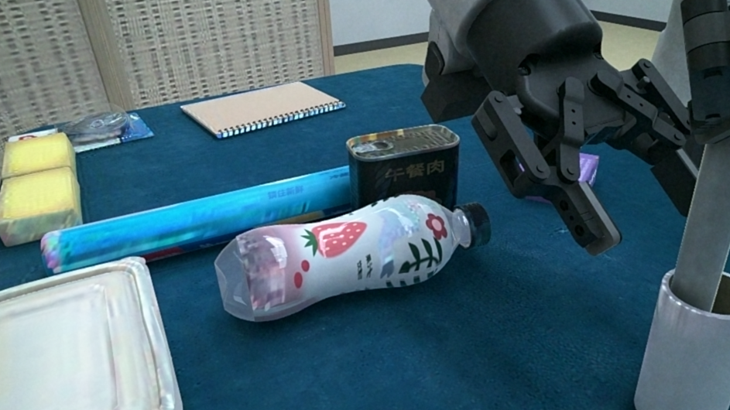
what depth is the strawberry drink bottle at (395, 237) at
Use a full sentence.

Measured from the camera, the strawberry drink bottle at (395, 237) is 39.9 cm away.

Estimate how far from the lens the brown spiral notebook at (253, 104) is. Use a full sentence.

In this image, the depth of the brown spiral notebook at (253, 104) is roughly 84.0 cm.

Please report the distance between the lens and the spot at pixel (25, 220). Use a full sentence.

Looking through the camera, the spot at pixel (25, 220) is about 51.3 cm away.

which is nearer, the yellow sponge at (18, 196) or the spot at pixel (572, 51)
Use a full sentence.

Of the yellow sponge at (18, 196) and the spot at pixel (572, 51), the camera is closer to the spot at pixel (572, 51).

What's the camera depth reading for the spot at pixel (584, 80)? Use a full sentence.

The distance between the camera and the spot at pixel (584, 80) comes out to 33.5 cm.

Is the spot at pixel (674, 169) nearer than 20 cm to the camera or not?

Nope

How far does the spot at pixel (655, 329) lie from the point of view of this shot? Use a full sentence.

The photo places the spot at pixel (655, 329) at a depth of 29.5 cm.

